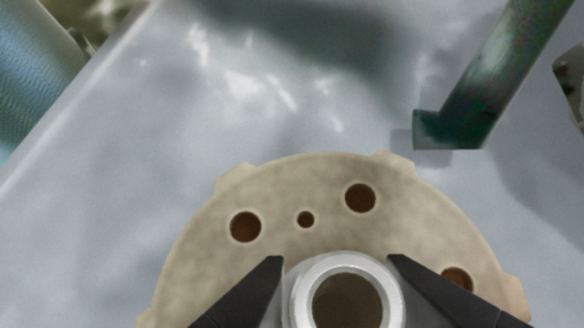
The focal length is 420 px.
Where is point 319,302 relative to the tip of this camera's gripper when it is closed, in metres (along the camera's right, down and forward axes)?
(-0.002, 0.009, 0.004)

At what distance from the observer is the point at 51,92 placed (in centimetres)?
31.7

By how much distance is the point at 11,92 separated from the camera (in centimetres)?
28.1

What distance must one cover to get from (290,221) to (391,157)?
37mm

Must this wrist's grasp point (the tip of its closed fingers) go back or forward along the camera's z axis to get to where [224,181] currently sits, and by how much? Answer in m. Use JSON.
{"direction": "forward", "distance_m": 0.019}

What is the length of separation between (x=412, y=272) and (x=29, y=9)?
0.321 meters

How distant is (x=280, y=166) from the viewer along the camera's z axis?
129 mm

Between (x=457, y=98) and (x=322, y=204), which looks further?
(x=457, y=98)

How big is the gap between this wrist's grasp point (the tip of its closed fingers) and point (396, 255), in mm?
18

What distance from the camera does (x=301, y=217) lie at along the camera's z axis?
5.03 inches

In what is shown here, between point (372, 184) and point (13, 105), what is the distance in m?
0.275

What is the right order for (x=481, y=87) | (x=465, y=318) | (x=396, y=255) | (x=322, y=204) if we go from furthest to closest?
(x=481, y=87) > (x=322, y=204) > (x=396, y=255) > (x=465, y=318)

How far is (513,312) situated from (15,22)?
12.27 inches

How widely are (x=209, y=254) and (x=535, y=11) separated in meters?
0.122

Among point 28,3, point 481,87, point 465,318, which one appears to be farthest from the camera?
point 28,3

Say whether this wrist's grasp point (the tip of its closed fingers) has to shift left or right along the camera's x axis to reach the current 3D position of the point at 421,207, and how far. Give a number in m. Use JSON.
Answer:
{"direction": "right", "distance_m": 0.029}

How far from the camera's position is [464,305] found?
0.245 feet

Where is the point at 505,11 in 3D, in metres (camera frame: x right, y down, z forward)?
(0.070, -0.050, 0.137)

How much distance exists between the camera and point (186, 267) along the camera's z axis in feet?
0.384

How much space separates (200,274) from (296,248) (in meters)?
0.027

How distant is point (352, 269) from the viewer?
3.33 inches

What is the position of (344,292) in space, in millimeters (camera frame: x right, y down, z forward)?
(13, 33, 108)

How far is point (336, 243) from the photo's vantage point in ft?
0.392

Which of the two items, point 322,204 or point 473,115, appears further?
point 473,115

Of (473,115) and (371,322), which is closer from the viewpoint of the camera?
(371,322)

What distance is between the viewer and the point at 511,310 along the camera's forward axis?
0.112 m

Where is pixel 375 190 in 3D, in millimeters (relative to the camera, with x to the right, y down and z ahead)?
(25, 8, 126)
